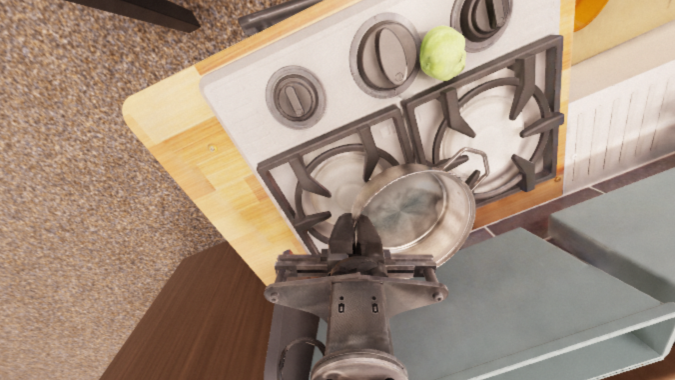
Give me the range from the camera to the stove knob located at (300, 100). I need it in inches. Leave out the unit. 7.5
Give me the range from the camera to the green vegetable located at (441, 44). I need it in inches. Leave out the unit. 6.6
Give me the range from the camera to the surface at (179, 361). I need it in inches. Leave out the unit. 20.2
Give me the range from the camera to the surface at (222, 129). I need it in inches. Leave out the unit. 8.9
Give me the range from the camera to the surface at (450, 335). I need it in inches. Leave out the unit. 6.7
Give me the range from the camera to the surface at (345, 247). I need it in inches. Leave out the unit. 5.7
